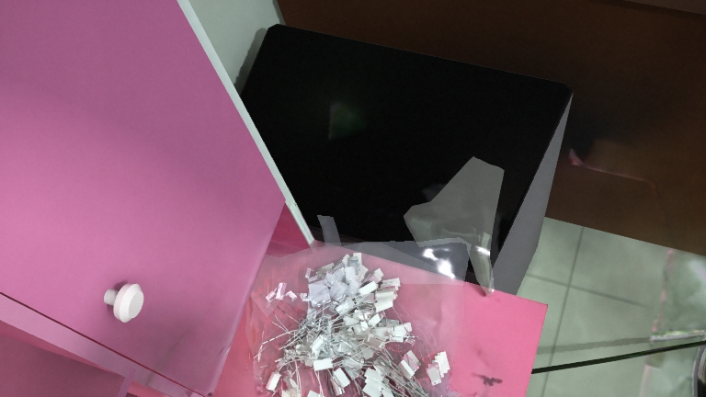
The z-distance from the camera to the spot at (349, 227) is 101 centimeters.
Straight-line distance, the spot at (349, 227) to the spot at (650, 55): 45 centimeters.
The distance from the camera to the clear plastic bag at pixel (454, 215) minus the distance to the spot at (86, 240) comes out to 47 centimeters.
